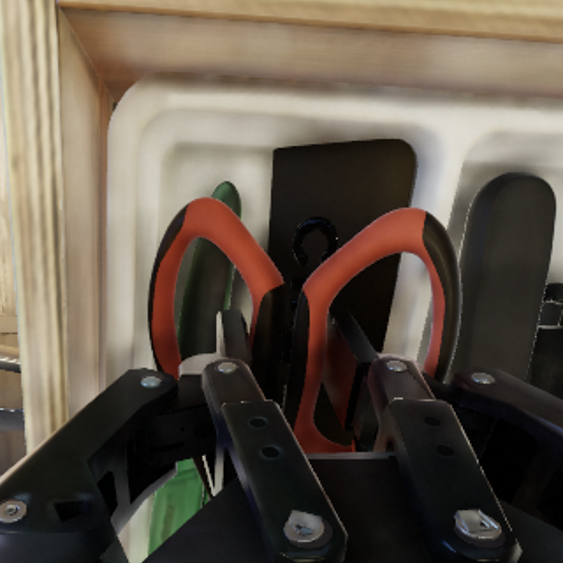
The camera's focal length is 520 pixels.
Q1. Estimate depth: the red handled shears near (x=305, y=340).
A) 0.261 m B) 0.446 m C) 0.089 m D) 0.153 m
A1. D

Q2. Is the point at (x=301, y=329) nearer to the camera than the point at (x=502, y=175), or the other way round?
A) the point at (x=301, y=329) B) the point at (x=502, y=175)
A2. A

Q3. Tell me the distance from the camera to the point at (x=268, y=175).
A) 0.410 m B) 0.210 m C) 0.107 m
A3. B

Q4. Depth reading at the point at (x=141, y=409)?
A) 0.238 m B) 0.157 m C) 0.068 m D) 0.104 m
A4. D

Q5. Give me the direct distance from the point at (x=502, y=175) to the red handled shears near (x=305, y=340).
A) 0.216 m B) 0.312 m C) 0.104 m D) 0.150 m
A5. C

Q6. What is the direct line distance between the point at (x=268, y=175) and the point at (x=109, y=308)?
A) 0.178 m B) 0.081 m
A6. B

Q7. Find which of the point at (x=280, y=533) and the point at (x=194, y=409) lies farther from the camera.
A) the point at (x=280, y=533) B) the point at (x=194, y=409)
A7. B

